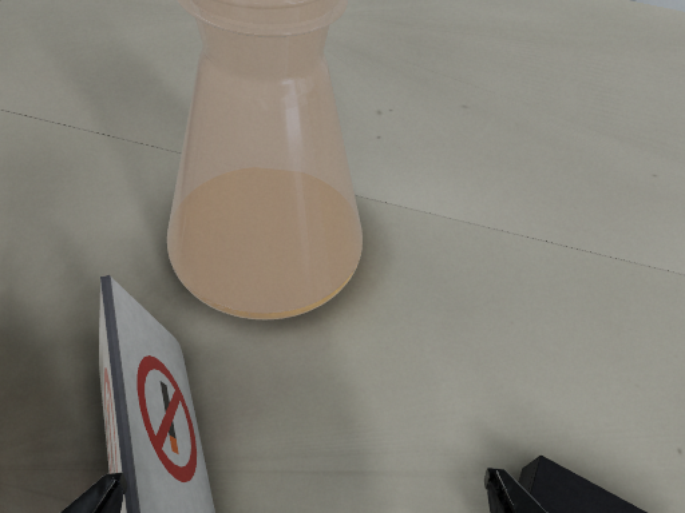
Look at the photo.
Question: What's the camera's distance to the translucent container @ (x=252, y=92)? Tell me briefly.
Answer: From where the picture was taken, the translucent container @ (x=252, y=92) is about 17.3 cm away.

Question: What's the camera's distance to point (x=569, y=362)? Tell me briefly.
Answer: From where the picture was taken, point (x=569, y=362) is about 25.3 cm away.

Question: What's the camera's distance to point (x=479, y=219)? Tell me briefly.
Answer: From where the picture was taken, point (x=479, y=219) is about 30.9 cm away.

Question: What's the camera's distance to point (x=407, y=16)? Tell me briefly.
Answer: From where the picture was taken, point (x=407, y=16) is about 46.4 cm away.

